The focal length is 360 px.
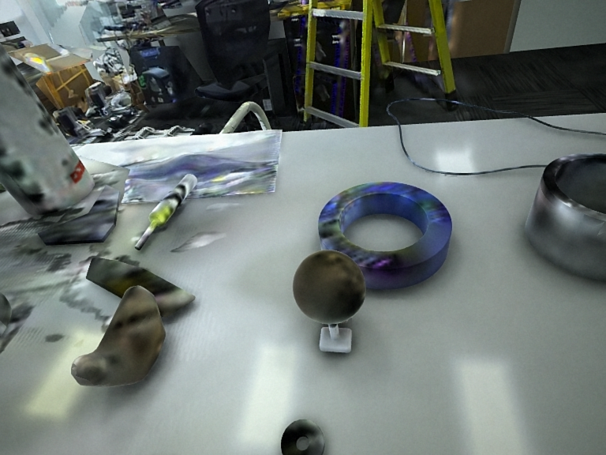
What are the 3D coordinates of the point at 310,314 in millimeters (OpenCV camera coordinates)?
(5, 54, 223)

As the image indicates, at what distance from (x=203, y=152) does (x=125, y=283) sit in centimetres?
23.2

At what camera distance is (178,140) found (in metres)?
0.537

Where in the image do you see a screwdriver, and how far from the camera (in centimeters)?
[165, 210], 38.3 centimeters

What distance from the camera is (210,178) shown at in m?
0.443

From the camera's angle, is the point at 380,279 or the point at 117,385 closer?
the point at 117,385

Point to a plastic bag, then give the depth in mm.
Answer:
[227,160], 461 mm

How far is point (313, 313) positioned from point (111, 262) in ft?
0.752

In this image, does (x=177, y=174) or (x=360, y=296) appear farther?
(x=177, y=174)

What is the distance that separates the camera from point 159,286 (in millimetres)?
313

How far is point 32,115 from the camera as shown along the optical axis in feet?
1.271

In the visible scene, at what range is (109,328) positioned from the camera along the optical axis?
247 mm

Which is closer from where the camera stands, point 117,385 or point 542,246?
point 117,385

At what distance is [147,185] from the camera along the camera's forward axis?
44.7cm

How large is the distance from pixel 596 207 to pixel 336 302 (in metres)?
0.261

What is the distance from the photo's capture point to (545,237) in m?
0.277

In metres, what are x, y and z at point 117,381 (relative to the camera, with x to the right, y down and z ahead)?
(-0.119, 0.099, 0.230)

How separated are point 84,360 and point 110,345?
2.0cm

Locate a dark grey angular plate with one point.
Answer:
(89,223)

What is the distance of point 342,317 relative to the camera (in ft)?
0.721
